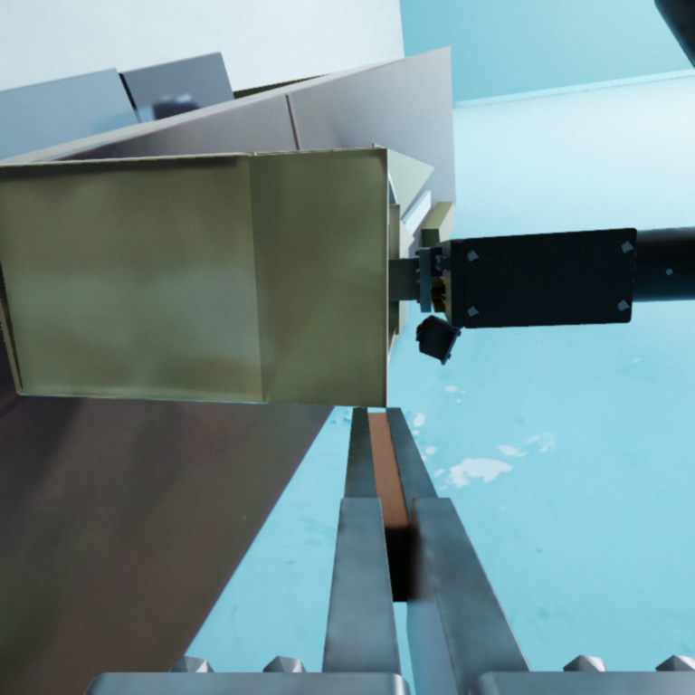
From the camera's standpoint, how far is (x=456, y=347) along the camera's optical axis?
0.76 m

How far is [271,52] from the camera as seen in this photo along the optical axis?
170.8 centimetres

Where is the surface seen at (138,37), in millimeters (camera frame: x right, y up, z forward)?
(-552, 820, 1184)

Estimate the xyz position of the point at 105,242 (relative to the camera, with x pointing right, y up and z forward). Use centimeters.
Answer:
(-8.7, 3.8, 16.1)

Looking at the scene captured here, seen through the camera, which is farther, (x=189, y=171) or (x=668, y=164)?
(x=668, y=164)

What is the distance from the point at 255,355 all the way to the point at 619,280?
16.9 centimetres

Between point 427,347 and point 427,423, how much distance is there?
0.36m

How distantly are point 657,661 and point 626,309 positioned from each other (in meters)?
0.33

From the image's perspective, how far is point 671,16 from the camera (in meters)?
0.31

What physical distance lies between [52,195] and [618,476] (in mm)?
567

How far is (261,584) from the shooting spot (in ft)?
1.53

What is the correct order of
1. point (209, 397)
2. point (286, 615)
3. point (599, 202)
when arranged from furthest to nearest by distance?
1. point (599, 202)
2. point (286, 615)
3. point (209, 397)

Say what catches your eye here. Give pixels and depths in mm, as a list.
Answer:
- brown cardboard box (119, 257): 161 mm

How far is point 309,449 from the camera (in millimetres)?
617

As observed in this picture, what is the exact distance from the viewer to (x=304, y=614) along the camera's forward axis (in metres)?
0.43

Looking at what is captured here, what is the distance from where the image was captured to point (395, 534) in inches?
2.79

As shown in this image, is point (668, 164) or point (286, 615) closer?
point (286, 615)

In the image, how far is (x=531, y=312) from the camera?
0.21m
